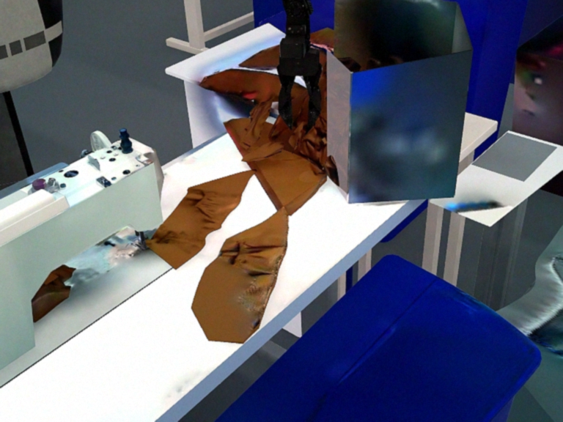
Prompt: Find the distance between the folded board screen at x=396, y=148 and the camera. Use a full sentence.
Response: The camera sees the folded board screen at x=396, y=148 at a depth of 1.30m.

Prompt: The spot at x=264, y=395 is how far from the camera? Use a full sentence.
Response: From where the picture was taken, the spot at x=264, y=395 is about 1.11m away.

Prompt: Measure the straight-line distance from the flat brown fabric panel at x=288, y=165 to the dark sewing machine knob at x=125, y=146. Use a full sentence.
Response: The actual distance between the flat brown fabric panel at x=288, y=165 and the dark sewing machine knob at x=125, y=146 is close to 0.44m.

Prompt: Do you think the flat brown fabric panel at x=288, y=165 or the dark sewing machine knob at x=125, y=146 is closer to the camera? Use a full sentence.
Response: Between the flat brown fabric panel at x=288, y=165 and the dark sewing machine knob at x=125, y=146, the one closer to the camera is the dark sewing machine knob.

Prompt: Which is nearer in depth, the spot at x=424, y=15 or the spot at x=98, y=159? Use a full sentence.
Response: When the spot at x=424, y=15 and the spot at x=98, y=159 are compared by distance to the camera, the closer is the spot at x=98, y=159.

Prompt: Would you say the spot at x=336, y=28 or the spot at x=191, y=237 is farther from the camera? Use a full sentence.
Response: Comparing the spot at x=336, y=28 with the spot at x=191, y=237, the object at greater depth is the spot at x=336, y=28.

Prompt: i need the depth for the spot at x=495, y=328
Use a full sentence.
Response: The camera is separated from the spot at x=495, y=328 by 1.21m.

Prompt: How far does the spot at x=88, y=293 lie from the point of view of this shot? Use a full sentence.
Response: Along the camera's viewing axis, the spot at x=88, y=293 is 1.19m out.

